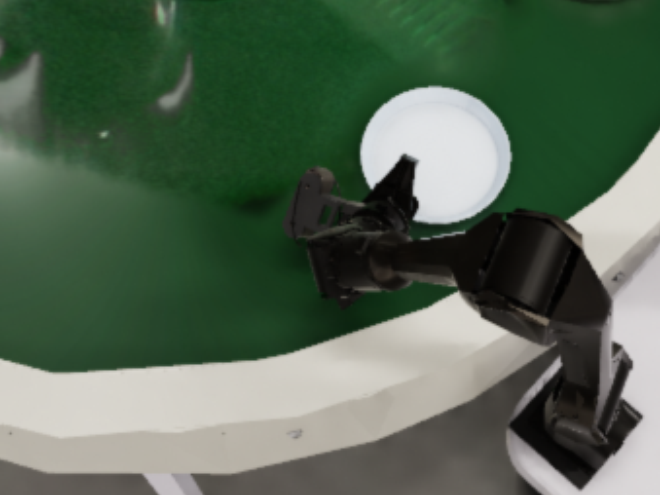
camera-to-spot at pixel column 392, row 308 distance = 5.1 ft
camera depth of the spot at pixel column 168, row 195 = 5.3 ft
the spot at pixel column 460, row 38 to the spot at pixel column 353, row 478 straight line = 3.0 ft
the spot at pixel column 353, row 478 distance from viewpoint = 7.6 ft
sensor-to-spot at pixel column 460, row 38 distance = 5.5 ft
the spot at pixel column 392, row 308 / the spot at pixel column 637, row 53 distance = 1.5 ft
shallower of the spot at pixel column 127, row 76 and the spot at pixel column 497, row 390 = The spot at pixel column 127, row 76
